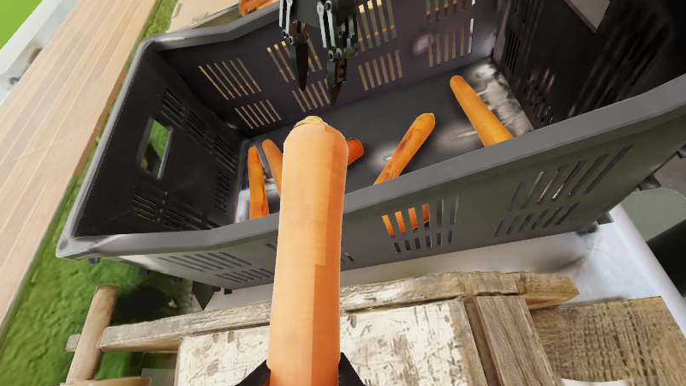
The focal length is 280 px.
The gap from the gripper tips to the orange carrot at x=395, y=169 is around 371 mm.
